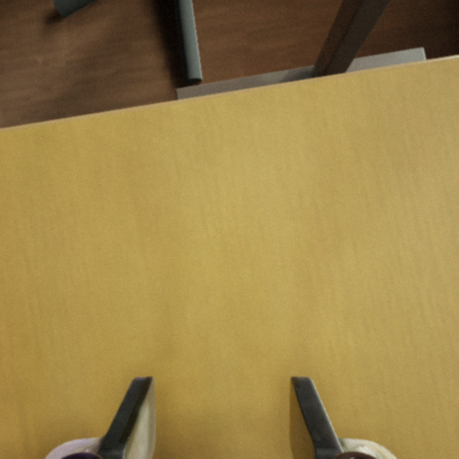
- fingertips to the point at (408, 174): 10.1 cm
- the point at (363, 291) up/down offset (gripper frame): 3.1 cm up
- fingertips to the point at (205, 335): 2.3 cm
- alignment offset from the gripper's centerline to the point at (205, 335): 0.6 cm to the left; 1.6 cm up
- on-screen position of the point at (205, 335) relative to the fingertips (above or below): above
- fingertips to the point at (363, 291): 6.1 cm
